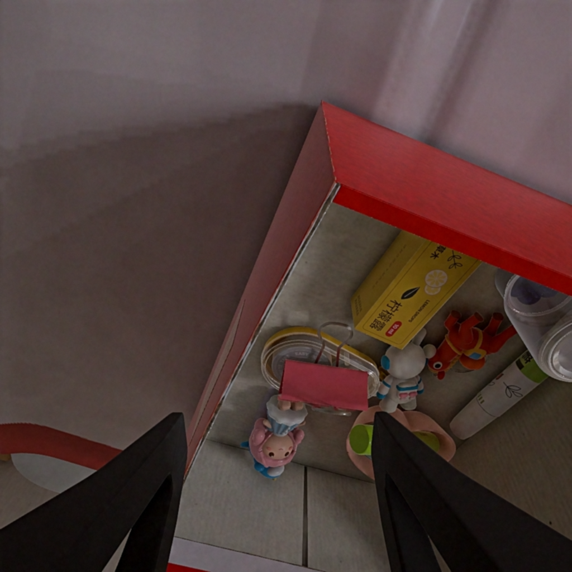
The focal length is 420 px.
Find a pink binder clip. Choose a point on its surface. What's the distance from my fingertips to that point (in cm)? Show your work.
Where the fingertips would meet: pixel (279, 430), depth ≈ 11.0 cm
Pink binder clip: pixel (335, 390), depth ≈ 24.4 cm
Ahead = object depth - fingertip depth = 24.4 - 11.0 = 13.4 cm
Right of the fingertips ≈ 3.1 cm
Down from the fingertips ≈ 2.3 cm
Total distance = √(ahead² + right² + down²) = √(13.4² + 3.1² + 2.3²) = 13.9 cm
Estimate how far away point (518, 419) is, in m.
0.274
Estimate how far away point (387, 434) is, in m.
0.094
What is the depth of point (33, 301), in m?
0.299
